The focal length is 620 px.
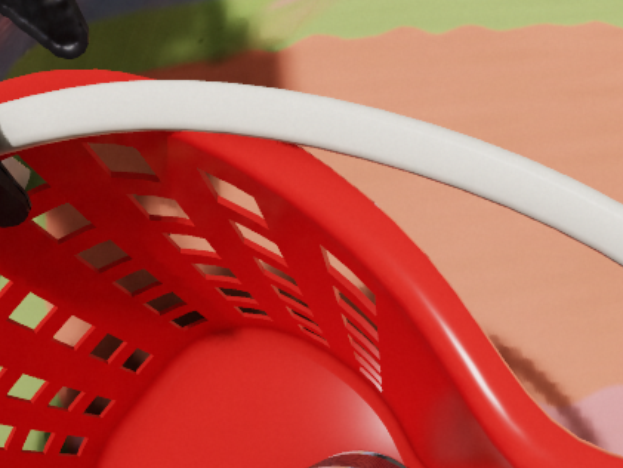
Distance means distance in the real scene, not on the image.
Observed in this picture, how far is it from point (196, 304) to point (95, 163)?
0.079 m

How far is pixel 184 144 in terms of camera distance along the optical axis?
0.082 m

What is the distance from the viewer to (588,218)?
65 mm

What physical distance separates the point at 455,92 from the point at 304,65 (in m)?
0.057

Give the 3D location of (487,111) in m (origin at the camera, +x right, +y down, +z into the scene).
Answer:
(0.062, -0.043, 0.212)

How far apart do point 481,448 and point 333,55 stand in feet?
0.596

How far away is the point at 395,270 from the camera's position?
7.0 cm

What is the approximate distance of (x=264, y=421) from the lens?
0.623 ft

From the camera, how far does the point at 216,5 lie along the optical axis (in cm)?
24.2

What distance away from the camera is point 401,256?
0.071 metres

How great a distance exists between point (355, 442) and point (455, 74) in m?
0.132

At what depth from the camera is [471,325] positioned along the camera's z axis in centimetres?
6.8

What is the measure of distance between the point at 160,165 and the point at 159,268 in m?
0.056

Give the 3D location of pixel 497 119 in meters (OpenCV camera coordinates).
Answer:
(0.066, -0.040, 0.210)

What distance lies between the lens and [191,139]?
0.262ft

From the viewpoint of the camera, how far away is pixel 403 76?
0.221 metres

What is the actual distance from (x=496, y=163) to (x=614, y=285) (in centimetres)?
14.6

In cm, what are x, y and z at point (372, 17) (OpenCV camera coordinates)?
(2.2, -8.4, 23.0)
